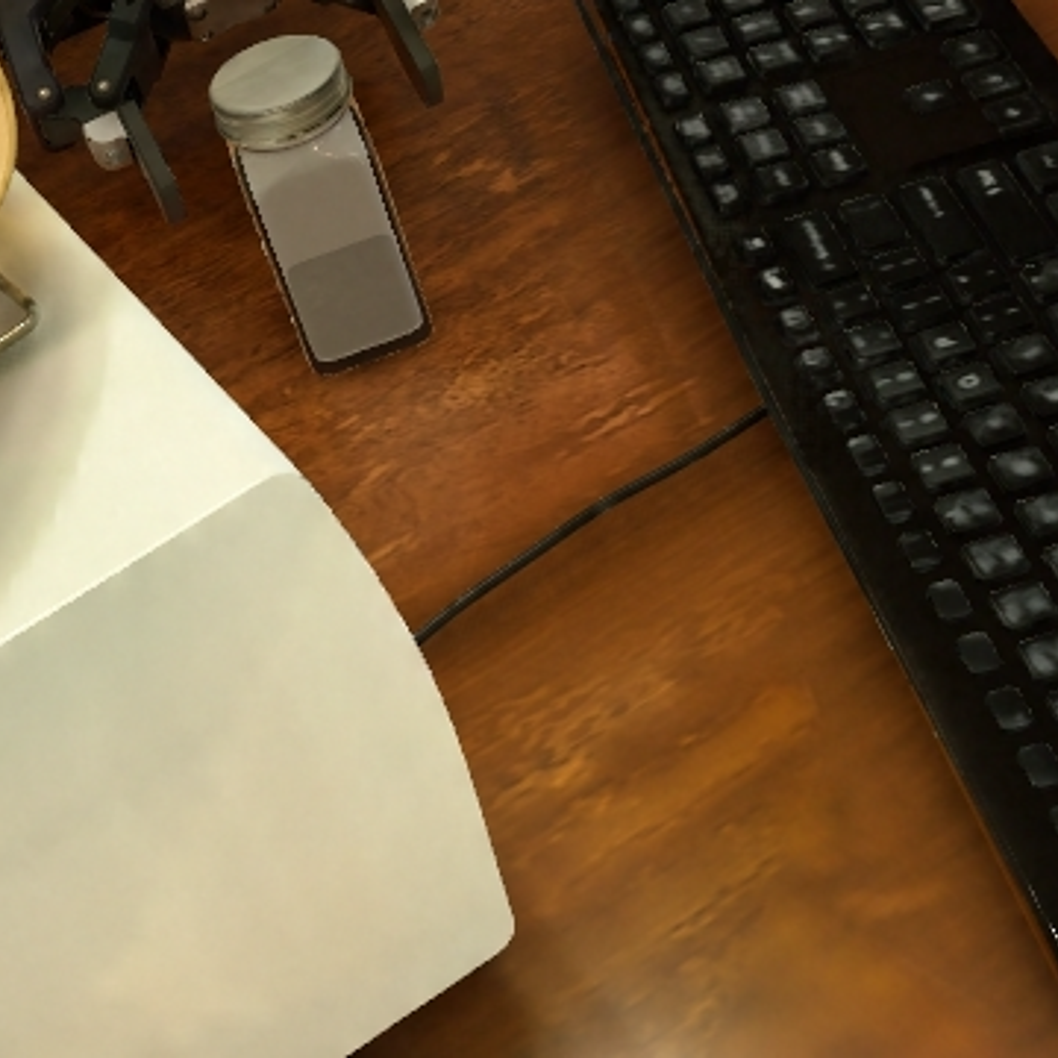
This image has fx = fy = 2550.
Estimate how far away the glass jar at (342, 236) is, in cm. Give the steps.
Actual size ≈ 4.2 cm
Edges: (270, 262), (396, 217)
Size in the image = √((396 − 270)² + (262 − 217)²) = 134 px
Distance from the camera = focal length × actual size / size in the image = 2550 × 4.2 / 134 = 79.9 cm
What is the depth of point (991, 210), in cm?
78.6
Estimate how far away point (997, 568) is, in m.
0.685
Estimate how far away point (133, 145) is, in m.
0.818
